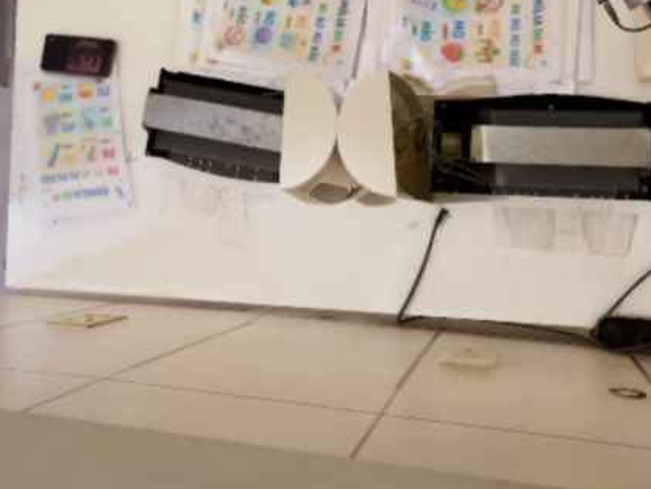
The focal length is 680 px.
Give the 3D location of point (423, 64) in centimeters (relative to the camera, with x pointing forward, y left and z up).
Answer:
(118.1, -17.4, 31.8)

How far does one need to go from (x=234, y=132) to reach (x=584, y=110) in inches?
23.75

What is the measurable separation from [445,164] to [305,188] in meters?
0.34

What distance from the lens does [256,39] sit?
1.29 m

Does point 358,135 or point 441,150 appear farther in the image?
point 441,150

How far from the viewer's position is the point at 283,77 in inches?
50.31

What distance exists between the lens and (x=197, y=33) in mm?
1329

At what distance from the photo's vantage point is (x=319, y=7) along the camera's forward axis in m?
1.25

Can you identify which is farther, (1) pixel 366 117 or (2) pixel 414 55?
(2) pixel 414 55

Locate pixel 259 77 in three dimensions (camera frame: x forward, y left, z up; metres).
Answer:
(1.296, 0.123, 0.319)

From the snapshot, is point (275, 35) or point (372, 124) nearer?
point (372, 124)

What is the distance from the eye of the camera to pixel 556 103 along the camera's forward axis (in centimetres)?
111.2

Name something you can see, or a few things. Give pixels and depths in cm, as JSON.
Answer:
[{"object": "black smartphone", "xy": [58, 52], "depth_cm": 140.0}, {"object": "clear plastic paper tray", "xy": [553, 219], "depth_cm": 109.8}, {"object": "beige cover", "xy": [386, 171], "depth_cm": 86.1}]

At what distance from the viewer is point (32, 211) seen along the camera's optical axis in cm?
144.1

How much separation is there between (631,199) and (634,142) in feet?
0.34

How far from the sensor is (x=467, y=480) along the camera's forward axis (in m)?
0.55

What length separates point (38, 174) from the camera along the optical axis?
56.47 inches

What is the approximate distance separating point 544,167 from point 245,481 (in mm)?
785
